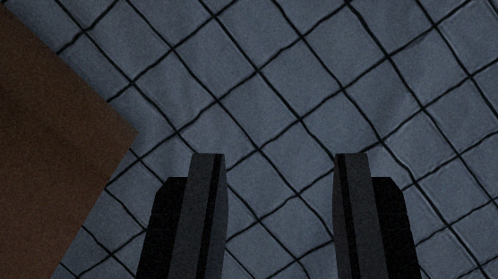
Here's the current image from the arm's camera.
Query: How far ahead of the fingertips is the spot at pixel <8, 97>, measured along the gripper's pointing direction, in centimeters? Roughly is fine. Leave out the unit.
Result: 21
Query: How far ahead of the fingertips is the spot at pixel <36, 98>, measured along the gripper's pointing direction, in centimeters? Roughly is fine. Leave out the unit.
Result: 22
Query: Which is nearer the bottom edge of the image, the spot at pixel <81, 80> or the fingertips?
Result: the fingertips
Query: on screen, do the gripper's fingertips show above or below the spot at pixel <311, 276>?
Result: above
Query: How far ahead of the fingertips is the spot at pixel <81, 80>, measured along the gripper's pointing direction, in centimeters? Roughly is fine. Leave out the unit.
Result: 27
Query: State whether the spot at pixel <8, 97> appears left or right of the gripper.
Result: left
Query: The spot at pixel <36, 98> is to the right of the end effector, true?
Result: no
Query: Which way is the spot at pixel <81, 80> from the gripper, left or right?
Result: left
